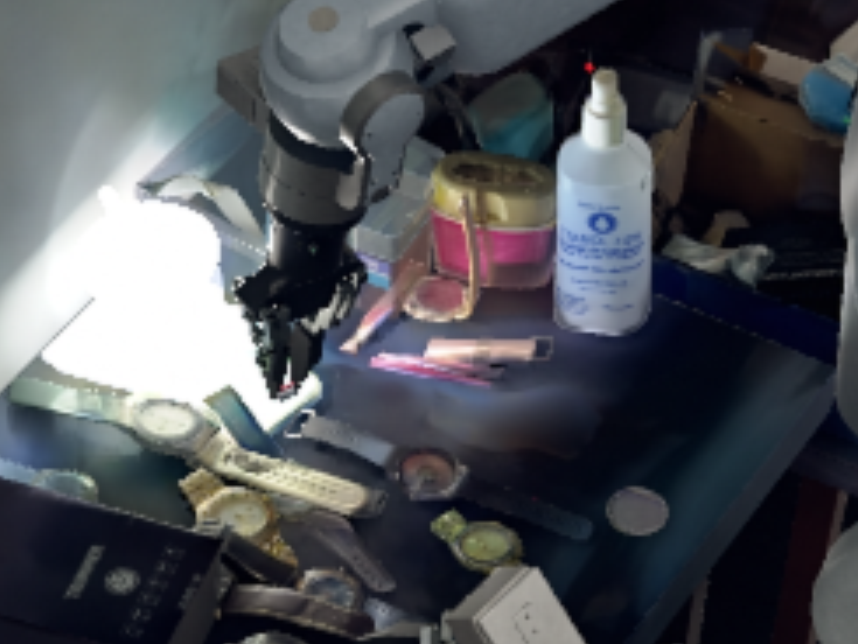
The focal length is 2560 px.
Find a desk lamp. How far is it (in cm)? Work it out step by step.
Position in the image: (162, 260)
Endpoints: (74, 261), (178, 297)
Span in pixels = √((178 − 74)² + (297 − 261)²) = 110 px
Physical span ≈ 8.0 cm
Depth = focal length × physical span / span in pixels = 2560 × 8.0 / 110 = 186.2 cm
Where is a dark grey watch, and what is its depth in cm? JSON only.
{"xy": [404, 470], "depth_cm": 183.9}
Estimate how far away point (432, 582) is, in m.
1.779
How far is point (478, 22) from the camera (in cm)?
158.4
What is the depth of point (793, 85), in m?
2.279
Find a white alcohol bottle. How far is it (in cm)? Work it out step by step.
Position in the image: (586, 271)
Endpoints: (557, 232), (650, 232)
Span in pixels = 650 − 557 = 93 px
Physical span ≈ 6.8 cm
Depth = focal length × physical span / span in pixels = 2560 × 6.8 / 93 = 187.2 cm
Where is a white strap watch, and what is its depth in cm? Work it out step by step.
Position in the image: (180, 428)
Endpoints: (34, 378), (385, 499)
Span in pixels = √((385 − 34)² + (499 − 378)²) = 371 px
Physical span ≈ 27.5 cm
Depth = focal length × physical span / span in pixels = 2560 × 27.5 / 371 = 189.8 cm
